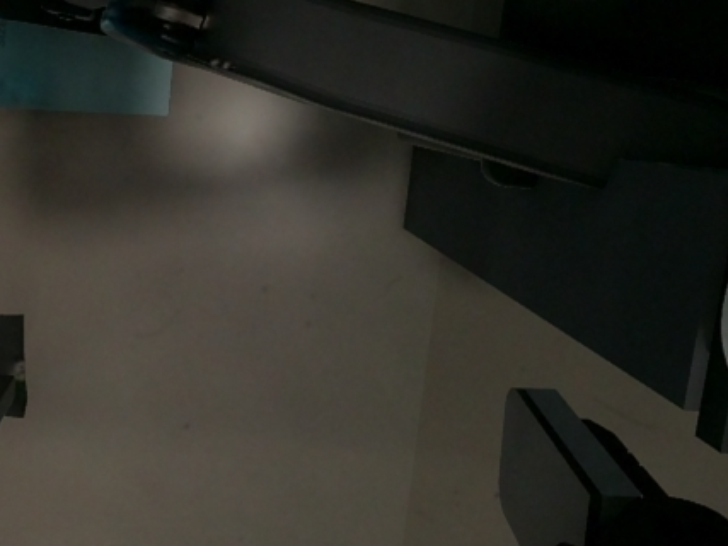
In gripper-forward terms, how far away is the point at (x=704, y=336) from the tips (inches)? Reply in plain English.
The approach depth from the fingertips to the point at (x=704, y=336) is about 13.7 inches.
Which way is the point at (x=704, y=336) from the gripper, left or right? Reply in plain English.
To center on the point at (x=704, y=336), the arm must translate right.
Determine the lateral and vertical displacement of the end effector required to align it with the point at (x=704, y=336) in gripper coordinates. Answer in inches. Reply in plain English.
The alignment correction needed for the point at (x=704, y=336) in the gripper's own frame is 10.3 inches right and 4.3 inches down.
